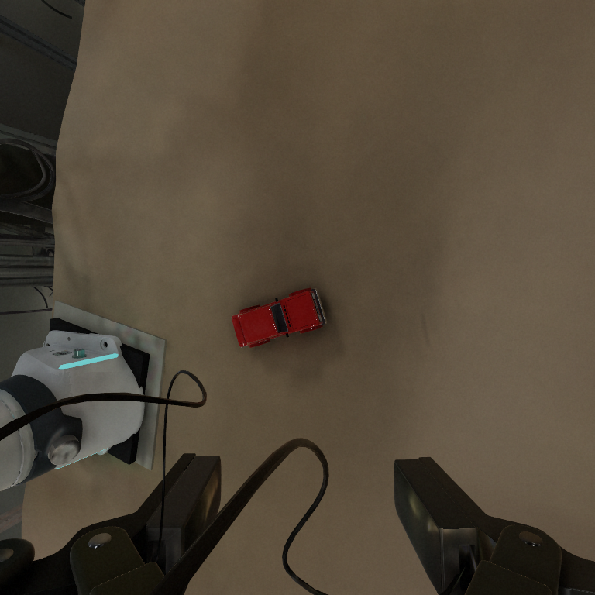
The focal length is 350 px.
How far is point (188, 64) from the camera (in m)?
0.450
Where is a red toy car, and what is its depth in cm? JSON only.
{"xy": [269, 318], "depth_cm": 38.1}
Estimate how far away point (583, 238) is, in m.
0.303
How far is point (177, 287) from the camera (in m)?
0.482
